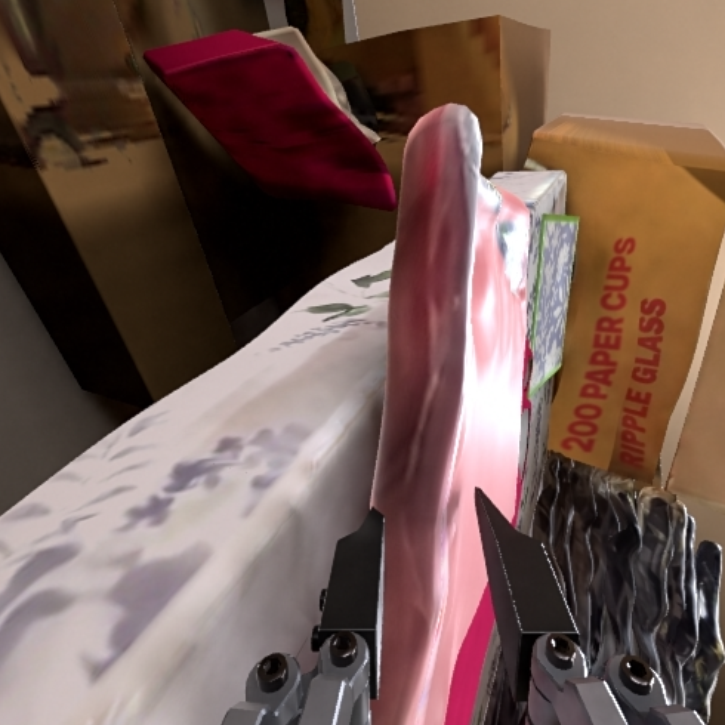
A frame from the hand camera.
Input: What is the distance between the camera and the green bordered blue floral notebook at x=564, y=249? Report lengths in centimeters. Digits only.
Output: 50.6
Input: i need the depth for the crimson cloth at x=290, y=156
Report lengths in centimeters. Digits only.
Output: 48.2
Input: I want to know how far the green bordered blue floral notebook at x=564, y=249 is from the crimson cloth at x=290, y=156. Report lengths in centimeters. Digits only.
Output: 34.5
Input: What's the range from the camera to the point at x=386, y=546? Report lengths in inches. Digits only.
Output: 5.2
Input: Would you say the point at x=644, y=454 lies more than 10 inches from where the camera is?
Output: Yes.
